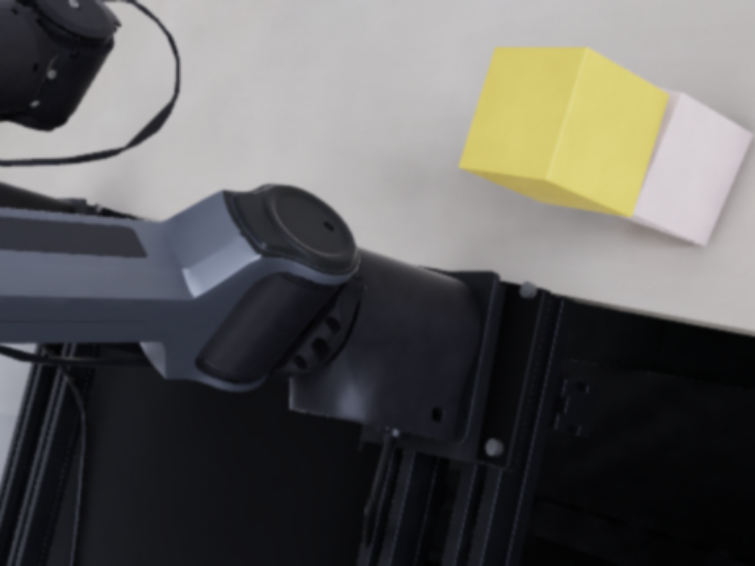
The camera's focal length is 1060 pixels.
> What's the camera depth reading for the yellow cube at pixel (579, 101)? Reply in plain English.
Looking through the camera, the yellow cube at pixel (579, 101) is about 45.5cm away.
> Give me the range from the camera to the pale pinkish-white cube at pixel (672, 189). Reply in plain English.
The pale pinkish-white cube at pixel (672, 189) appears at a camera distance of 50.0cm.
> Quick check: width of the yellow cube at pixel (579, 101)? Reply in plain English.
The estimated width of the yellow cube at pixel (579, 101) is 8.3cm.
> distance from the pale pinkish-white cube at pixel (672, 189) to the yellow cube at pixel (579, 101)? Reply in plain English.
The pale pinkish-white cube at pixel (672, 189) and the yellow cube at pixel (579, 101) are 7.6cm apart.
